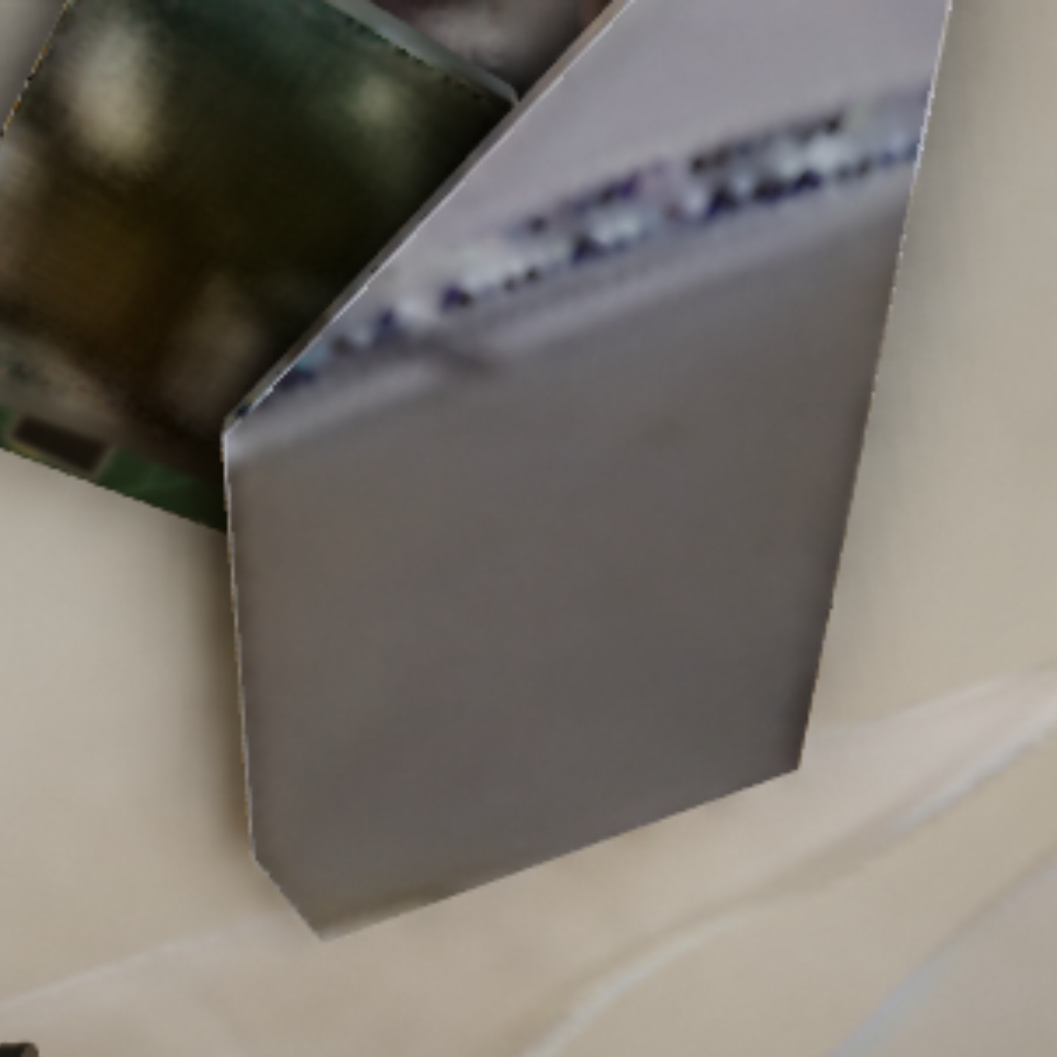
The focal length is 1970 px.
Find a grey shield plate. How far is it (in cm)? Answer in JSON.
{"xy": [673, 218], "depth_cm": 10.0}
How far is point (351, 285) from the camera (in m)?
0.105
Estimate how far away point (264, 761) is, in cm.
12.9
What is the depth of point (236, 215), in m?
0.104
